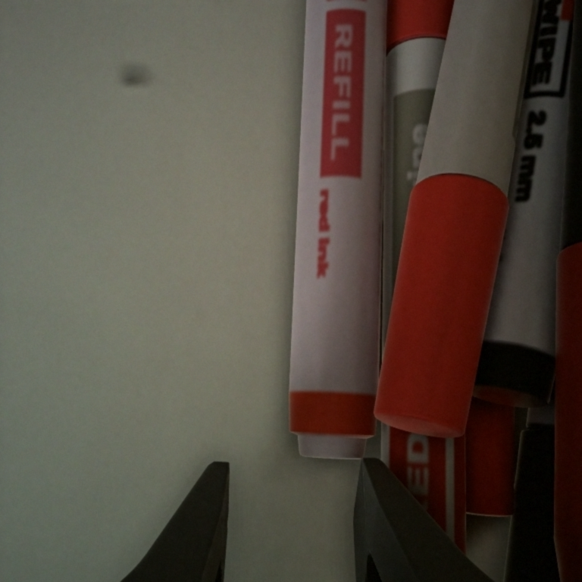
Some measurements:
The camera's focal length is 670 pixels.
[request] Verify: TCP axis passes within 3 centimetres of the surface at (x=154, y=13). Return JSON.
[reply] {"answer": false}
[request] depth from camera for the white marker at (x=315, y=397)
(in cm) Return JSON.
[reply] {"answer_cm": 11.2}
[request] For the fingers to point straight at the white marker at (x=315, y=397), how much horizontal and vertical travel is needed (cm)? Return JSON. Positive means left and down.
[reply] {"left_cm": -0.4, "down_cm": -1.4}
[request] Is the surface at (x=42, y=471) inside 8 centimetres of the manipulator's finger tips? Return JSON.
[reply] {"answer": true}
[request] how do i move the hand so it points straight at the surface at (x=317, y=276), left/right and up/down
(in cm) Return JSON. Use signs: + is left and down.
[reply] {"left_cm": -0.4, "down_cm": -3.0}
